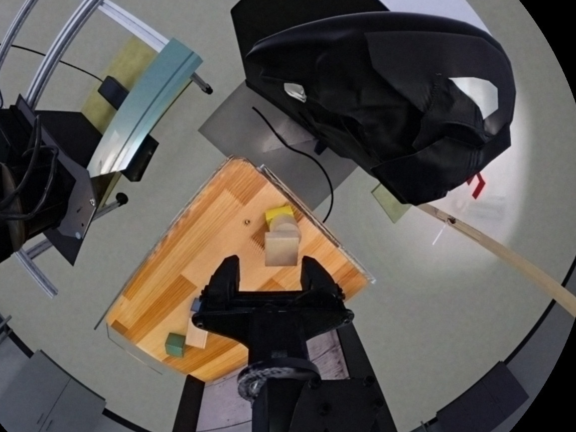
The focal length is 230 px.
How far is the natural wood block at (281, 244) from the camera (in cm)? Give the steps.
True size ≈ 3.2 cm
Edge pixels: (281, 231), (281, 266)
Apparent size = 266 − 231 = 35 px
Depth = focal length × true size / apparent size = 230 × 3.2 / 35 = 21.0 cm
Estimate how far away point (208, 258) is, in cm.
28.9
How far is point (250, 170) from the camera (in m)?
0.255
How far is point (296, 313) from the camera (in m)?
0.123
